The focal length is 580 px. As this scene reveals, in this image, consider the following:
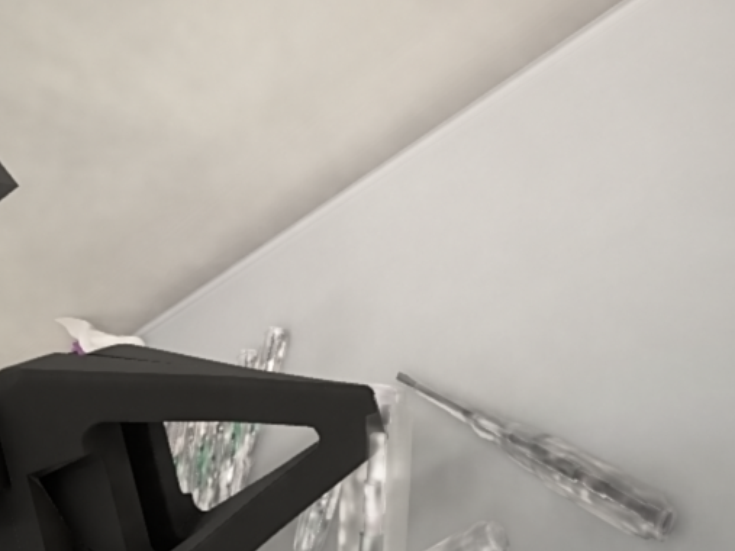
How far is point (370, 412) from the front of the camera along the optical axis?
0.14 meters

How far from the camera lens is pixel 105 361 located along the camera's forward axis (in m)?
0.13

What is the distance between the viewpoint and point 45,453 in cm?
12.0

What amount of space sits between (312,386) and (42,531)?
2.35 inches

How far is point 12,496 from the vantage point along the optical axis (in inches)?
4.70

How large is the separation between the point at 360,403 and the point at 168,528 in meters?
0.06

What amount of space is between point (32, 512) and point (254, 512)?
0.143 feet

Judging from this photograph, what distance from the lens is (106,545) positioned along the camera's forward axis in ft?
0.43

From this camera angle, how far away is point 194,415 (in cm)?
13.0

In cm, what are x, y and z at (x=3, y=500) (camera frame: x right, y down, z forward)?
(-7.2, 4.4, 12.0)

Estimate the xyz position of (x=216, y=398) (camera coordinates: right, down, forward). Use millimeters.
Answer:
(-34, 27, 132)

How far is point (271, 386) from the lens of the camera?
5.29 inches

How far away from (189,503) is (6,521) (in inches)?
2.12

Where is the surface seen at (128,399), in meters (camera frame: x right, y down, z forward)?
(-0.051, 0.026, 0.126)

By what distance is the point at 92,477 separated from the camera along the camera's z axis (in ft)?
0.42

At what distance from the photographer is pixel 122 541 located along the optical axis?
0.13 metres
